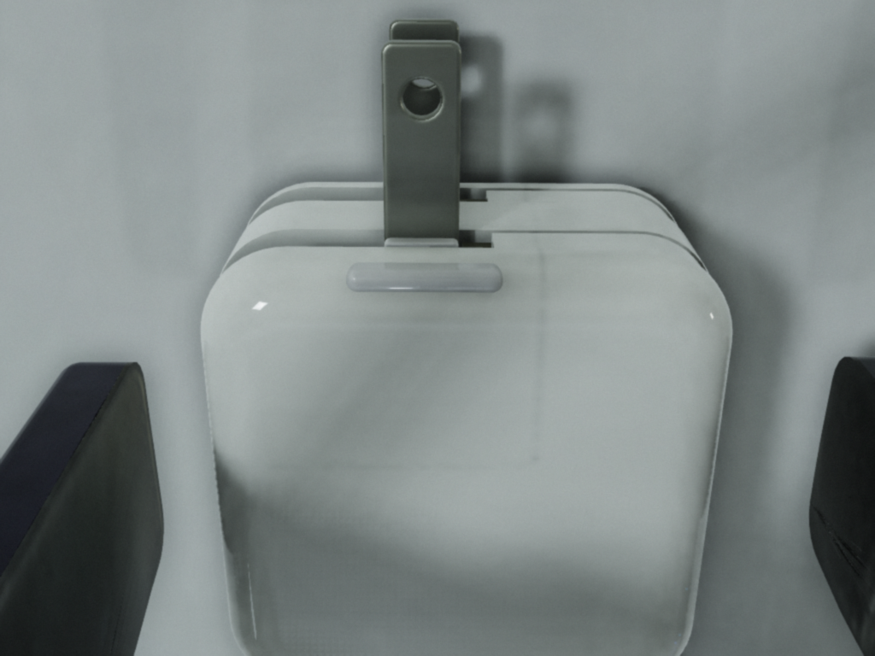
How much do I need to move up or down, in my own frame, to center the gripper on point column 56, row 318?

0.007m up

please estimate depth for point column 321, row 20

0.098m

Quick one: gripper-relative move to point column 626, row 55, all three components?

0.013m right / 0.035m up / 0.011m forward

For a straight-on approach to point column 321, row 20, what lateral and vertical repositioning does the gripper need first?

0.017m left / 0.038m up

